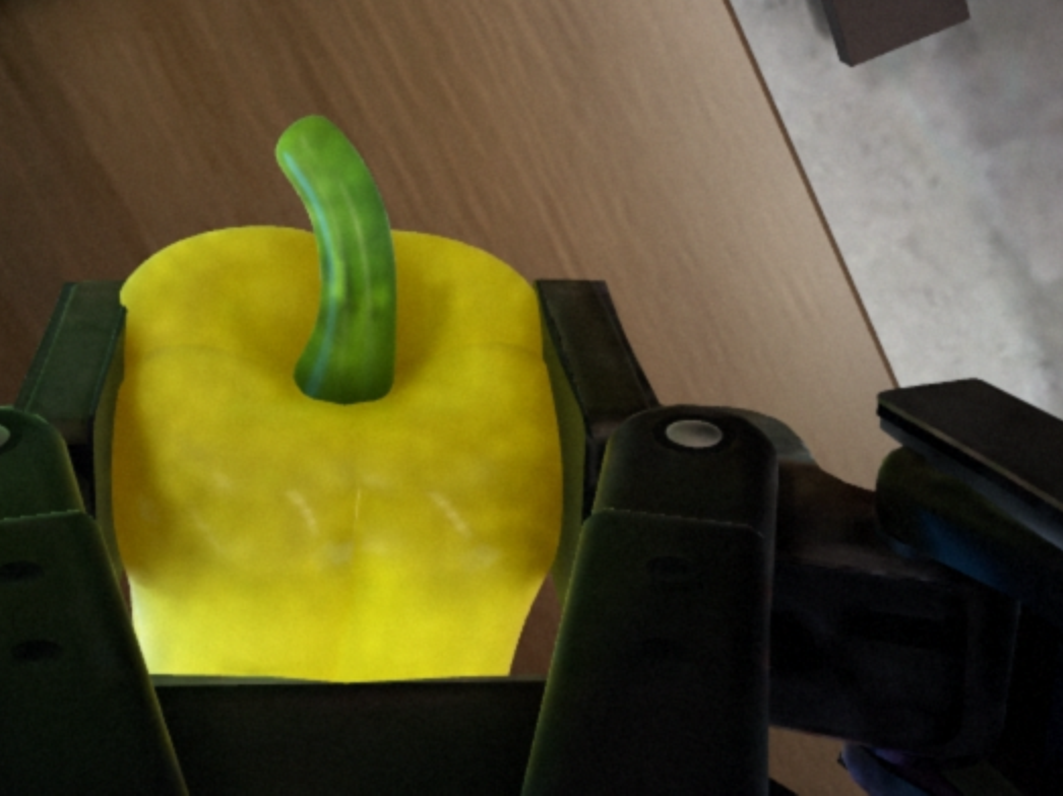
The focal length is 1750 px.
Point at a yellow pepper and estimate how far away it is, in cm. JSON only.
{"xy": [301, 522], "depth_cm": 14.6}
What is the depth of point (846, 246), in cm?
104.0
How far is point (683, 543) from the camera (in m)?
0.11
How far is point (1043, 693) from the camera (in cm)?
13.0
